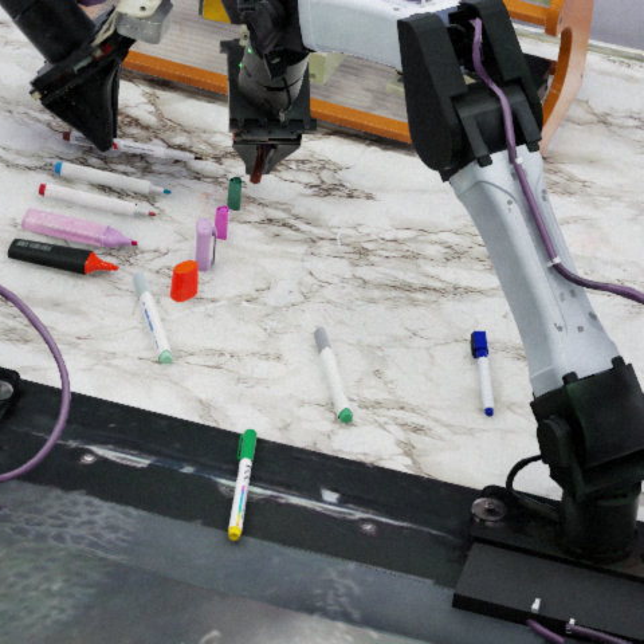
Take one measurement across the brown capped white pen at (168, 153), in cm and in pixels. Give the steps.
True size: about 8.7 cm
Edges: (114, 144), (203, 159)
Size in pixels = sqrt((203 - 114)^2 + (159 - 144)^2) = 90 px
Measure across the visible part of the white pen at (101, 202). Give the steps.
True size: about 11.2 cm
Edges: (39, 188), (155, 214)
Size in pixels = sqrt((155 - 39)^2 + (214 - 188)^2) = 119 px
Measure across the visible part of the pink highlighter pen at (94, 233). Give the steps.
True size: about 10.7 cm
Edges: (23, 217), (136, 243)
Size in pixels = sqrt((136 - 23)^2 + (243 - 217)^2) = 116 px
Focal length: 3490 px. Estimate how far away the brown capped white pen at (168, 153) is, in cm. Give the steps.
Distance from the camera = focal length * true size / size in pixels = 3490 * 8.7 / 90 = 337.4 cm
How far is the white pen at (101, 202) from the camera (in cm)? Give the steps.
Distance from the camera = focal length * true size / size in pixels = 3490 * 11.2 / 119 = 328.5 cm
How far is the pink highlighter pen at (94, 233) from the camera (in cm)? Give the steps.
Distance from the camera = focal length * true size / size in pixels = 3490 * 10.7 / 116 = 321.9 cm
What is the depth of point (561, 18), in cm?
322.6
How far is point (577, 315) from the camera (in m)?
2.784
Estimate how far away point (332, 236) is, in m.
3.201
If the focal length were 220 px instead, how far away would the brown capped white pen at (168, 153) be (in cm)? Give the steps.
Distance from the camera = focal length * true size / size in pixels = 220 * 8.7 / 90 = 21.3 cm
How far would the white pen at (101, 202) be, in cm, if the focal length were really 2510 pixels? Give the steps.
Distance from the camera = focal length * true size / size in pixels = 2510 * 11.2 / 119 = 236.2 cm
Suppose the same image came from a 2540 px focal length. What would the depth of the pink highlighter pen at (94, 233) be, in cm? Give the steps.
Distance from the camera = focal length * true size / size in pixels = 2540 * 10.7 / 116 = 234.3 cm
